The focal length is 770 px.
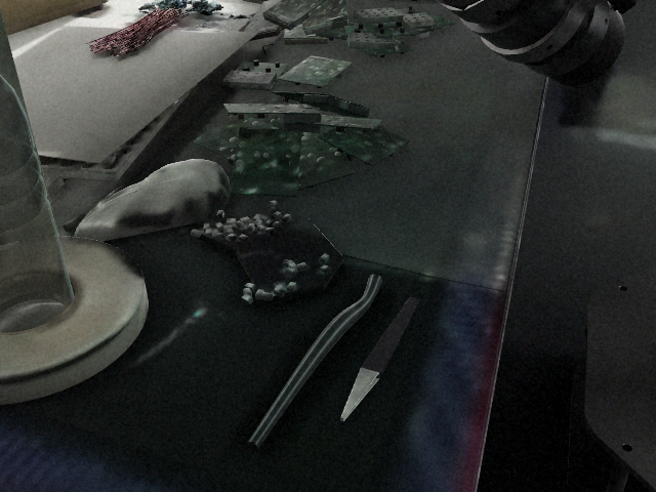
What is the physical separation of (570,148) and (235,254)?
194.2 centimetres

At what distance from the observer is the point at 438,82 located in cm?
85.5

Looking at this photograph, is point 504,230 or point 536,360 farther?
point 536,360

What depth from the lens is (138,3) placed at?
42.70 inches

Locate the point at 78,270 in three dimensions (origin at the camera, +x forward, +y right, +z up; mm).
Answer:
(541, -175, -17)

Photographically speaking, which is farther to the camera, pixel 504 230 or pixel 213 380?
pixel 504 230

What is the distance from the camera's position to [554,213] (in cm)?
201.3

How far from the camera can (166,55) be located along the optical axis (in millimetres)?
885

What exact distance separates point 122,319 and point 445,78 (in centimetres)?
51.2

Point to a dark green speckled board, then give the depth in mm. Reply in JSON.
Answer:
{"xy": [265, 160], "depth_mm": 667}

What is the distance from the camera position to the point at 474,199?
64.2 cm

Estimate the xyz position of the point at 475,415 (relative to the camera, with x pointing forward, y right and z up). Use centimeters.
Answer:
(44.3, 8.5, -9.8)

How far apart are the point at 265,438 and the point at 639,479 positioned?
2.216 ft

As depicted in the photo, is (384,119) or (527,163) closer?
(527,163)

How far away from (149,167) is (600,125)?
2.050m

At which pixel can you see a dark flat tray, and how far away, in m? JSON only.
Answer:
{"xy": [290, 248], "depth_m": 0.576}

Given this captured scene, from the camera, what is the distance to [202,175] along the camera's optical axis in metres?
0.645

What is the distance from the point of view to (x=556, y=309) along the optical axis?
1.685 metres

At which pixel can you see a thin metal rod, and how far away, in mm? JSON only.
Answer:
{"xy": [330, 337], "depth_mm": 487}

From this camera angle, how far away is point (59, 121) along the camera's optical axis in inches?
28.81
